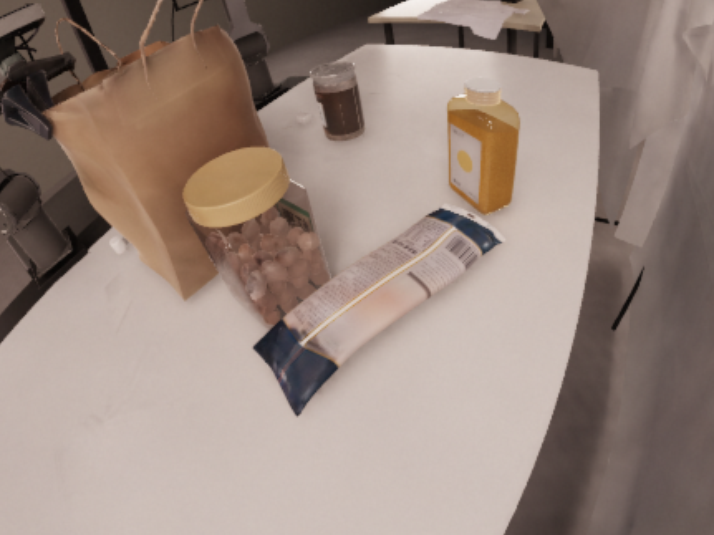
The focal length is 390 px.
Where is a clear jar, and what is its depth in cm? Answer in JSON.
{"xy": [252, 257], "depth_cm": 32.1}
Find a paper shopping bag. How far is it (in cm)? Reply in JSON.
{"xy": [126, 164], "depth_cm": 33.4}
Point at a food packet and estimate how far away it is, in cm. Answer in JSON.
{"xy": [398, 272], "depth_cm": 37.9}
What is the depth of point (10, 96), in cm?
28.8
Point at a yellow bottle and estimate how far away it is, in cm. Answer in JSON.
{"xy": [489, 153], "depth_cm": 37.8}
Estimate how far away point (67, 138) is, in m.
0.334
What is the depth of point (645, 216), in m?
0.974
